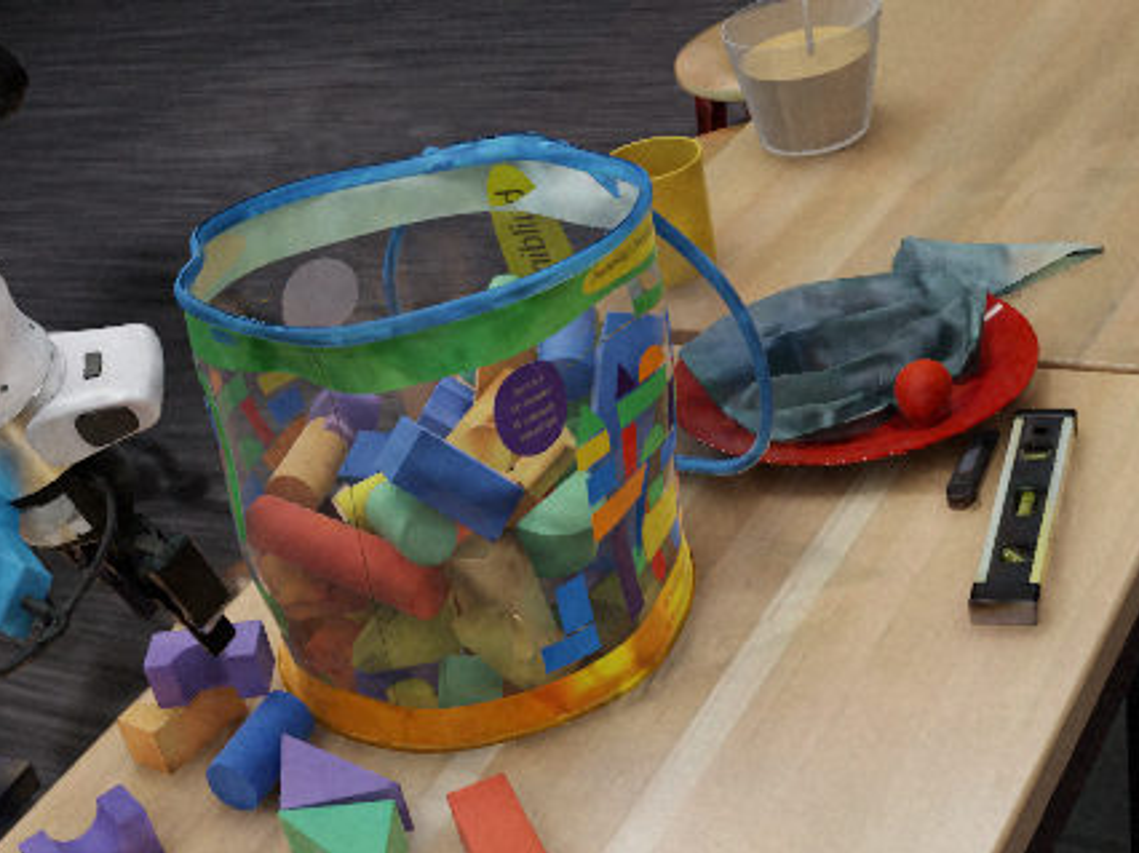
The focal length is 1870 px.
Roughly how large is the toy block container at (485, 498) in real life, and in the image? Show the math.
Real size: about 40.2 cm
Opposite edges: (425, 149), (571, 721)
Apparent size = sqrt((571 - 425)^2 + (721 - 149)^2) = 590 px
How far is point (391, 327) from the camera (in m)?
1.026
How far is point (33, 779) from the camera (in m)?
1.458
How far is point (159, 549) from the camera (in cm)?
103.4
